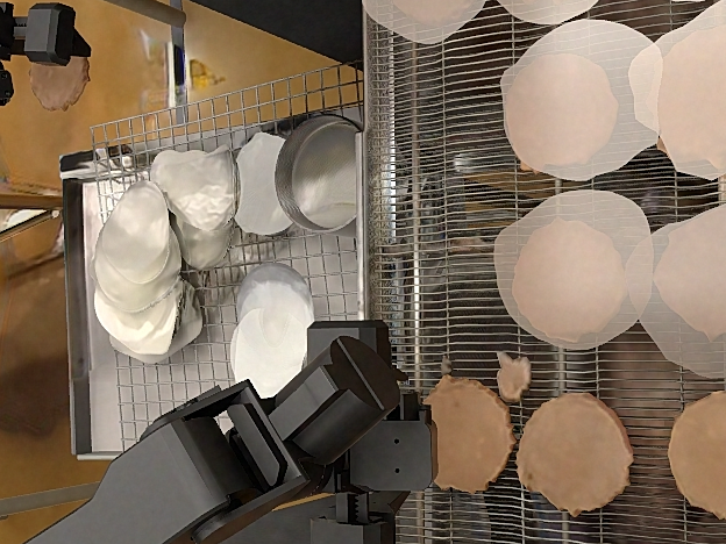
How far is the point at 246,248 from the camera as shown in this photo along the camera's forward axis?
1.380 m

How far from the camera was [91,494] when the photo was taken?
6.705 ft

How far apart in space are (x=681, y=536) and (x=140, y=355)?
75.6 cm

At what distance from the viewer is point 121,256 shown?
4.510 feet

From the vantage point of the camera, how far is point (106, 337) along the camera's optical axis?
1510mm

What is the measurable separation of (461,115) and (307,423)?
1.215 feet

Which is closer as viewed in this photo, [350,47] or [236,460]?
[236,460]

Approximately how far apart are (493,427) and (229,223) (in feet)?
2.014

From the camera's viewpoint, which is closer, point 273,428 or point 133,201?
point 273,428

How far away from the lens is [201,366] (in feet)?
4.632

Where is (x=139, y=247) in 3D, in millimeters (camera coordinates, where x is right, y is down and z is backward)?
(-297, -33, -1358)

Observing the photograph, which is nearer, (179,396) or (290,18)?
(290,18)

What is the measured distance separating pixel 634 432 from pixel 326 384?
63.0cm

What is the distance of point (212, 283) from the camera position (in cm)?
140.9

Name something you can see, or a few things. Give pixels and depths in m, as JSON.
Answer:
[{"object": "patty", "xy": [465, 431], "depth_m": 0.832}]

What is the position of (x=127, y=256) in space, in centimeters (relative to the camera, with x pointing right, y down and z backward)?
(-31.5, -2.1, -136.9)

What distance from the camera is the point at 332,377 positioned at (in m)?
0.599

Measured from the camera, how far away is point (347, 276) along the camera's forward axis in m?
1.293
